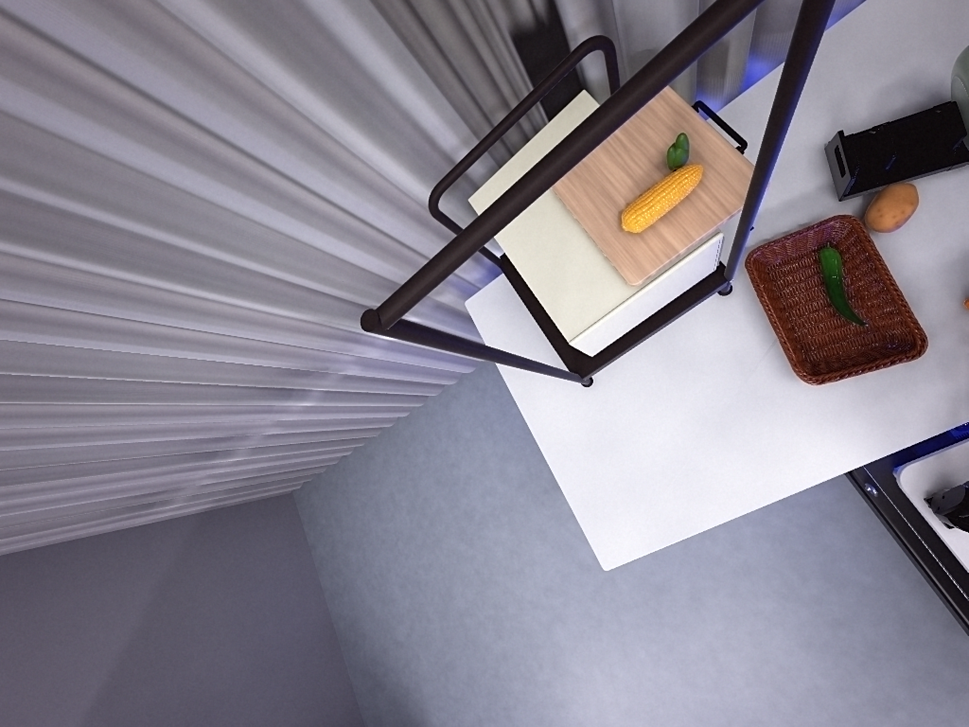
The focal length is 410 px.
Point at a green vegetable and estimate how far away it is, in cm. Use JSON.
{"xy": [828, 265], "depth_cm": 79.1}
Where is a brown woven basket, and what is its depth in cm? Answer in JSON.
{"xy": [766, 285], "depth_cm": 83.2}
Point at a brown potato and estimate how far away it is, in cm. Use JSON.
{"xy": [901, 203], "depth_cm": 73.5}
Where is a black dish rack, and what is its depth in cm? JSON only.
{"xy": [869, 162], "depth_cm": 80.7}
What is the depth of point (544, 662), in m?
1.729
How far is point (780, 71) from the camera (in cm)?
89.4
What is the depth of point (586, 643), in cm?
166.5
